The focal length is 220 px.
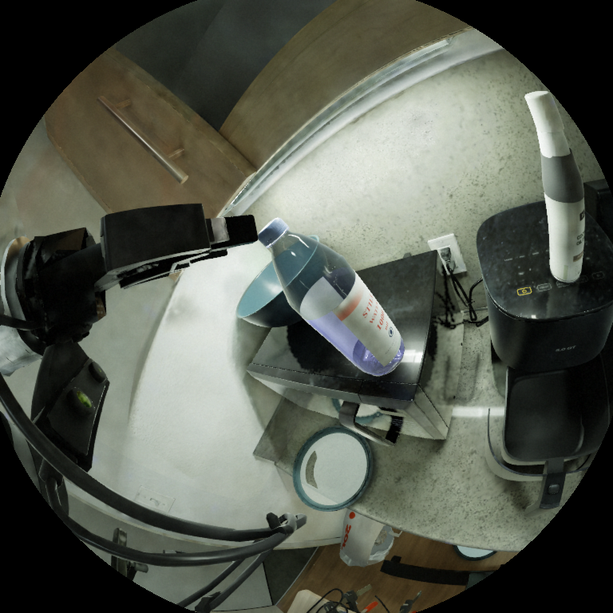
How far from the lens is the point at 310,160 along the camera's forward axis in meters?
0.432

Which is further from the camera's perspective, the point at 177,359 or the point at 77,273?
the point at 177,359

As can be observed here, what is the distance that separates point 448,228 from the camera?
1.351 feet

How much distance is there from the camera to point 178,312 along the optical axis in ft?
1.742

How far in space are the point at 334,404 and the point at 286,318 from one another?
8.47 inches

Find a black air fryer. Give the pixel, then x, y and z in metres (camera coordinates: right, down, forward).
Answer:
[539, 311], at (0.286, 0.006, 0.167)

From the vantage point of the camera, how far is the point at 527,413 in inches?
9.88

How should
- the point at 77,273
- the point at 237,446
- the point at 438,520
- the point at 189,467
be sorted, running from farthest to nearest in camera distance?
the point at 237,446, the point at 189,467, the point at 438,520, the point at 77,273

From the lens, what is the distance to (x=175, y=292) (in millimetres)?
533

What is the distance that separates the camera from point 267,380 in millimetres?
529

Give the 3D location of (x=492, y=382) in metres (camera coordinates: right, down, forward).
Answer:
(0.433, 0.178, 0.375)

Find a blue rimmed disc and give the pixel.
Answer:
[344,476]

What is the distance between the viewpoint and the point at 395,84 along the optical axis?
23.0cm

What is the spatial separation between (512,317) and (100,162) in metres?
0.739

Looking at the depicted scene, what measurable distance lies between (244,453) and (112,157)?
2.682 ft

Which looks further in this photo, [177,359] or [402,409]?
[177,359]

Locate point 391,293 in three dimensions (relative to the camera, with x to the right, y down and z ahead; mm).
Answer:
(166, -26, 417)

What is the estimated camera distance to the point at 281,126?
15.4cm

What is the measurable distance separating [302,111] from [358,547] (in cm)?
133.8
